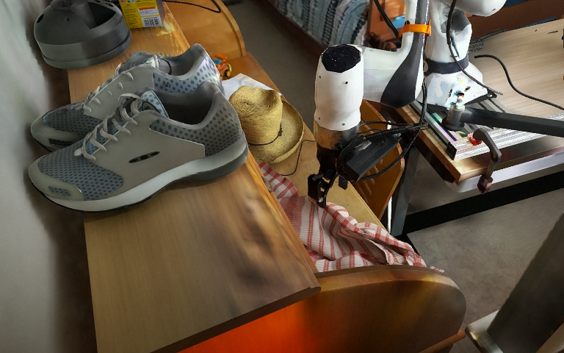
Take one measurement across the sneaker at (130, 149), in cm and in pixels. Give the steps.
Actual span ≈ 25.5 cm
Endpoints: (30, 182), (237, 114)
Span in pixels = √((237 - 30)² + (182 - 114)²) = 218 px
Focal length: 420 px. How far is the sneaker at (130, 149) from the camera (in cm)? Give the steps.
Depth = focal length · actual span / span in pixels = 420 · 25.5 / 218 = 49.1 cm
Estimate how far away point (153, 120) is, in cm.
47.5
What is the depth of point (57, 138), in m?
0.548
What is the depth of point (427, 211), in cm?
180.0
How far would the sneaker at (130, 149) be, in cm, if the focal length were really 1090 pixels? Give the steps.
Depth = focal length · actual span / span in pixels = 1090 · 25.5 / 218 = 127.5 cm
